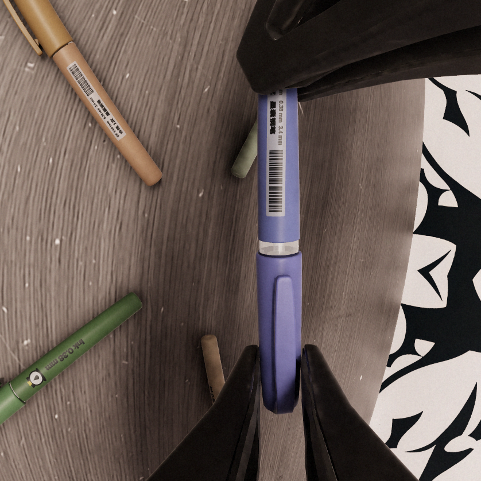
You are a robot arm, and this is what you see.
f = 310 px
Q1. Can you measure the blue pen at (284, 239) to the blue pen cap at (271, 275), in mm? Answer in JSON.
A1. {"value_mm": 10}

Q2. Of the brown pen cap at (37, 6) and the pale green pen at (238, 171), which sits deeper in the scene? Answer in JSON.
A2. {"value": "pale green pen"}

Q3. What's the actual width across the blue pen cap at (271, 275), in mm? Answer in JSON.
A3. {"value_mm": 13}

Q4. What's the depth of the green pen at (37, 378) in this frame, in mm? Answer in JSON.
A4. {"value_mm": 99}

